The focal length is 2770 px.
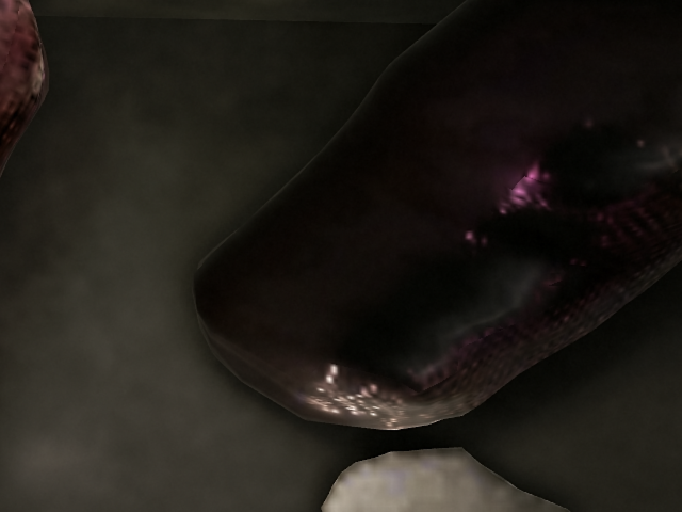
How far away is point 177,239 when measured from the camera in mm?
558

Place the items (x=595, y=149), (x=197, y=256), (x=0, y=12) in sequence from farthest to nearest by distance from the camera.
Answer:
(x=197, y=256) > (x=0, y=12) > (x=595, y=149)

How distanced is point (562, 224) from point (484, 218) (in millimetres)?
14

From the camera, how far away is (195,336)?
1.811ft

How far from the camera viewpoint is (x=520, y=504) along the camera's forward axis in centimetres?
52.9

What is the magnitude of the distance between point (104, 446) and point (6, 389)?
0.023 meters

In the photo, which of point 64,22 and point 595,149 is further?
point 64,22

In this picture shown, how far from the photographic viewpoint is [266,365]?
51.9cm

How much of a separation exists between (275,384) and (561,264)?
61mm

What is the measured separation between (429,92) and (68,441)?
105mm

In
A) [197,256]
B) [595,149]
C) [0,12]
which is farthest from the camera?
[197,256]

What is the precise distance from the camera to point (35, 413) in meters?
0.550

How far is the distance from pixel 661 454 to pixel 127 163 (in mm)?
123

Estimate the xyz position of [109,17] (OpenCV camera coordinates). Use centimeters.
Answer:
(-4.8, -4.9, 57.3)

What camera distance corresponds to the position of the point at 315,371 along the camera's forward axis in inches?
20.10

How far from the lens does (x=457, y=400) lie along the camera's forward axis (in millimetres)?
516

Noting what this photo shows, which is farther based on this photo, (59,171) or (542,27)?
(59,171)

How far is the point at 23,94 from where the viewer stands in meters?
0.525

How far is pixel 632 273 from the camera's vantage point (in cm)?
51.1

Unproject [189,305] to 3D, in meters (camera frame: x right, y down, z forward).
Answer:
(-0.030, 0.010, 0.554)

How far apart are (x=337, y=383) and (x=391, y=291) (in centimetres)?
2.0

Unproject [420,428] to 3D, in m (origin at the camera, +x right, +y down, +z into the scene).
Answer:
(0.016, 0.034, 0.543)

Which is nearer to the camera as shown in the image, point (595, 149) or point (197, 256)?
point (595, 149)
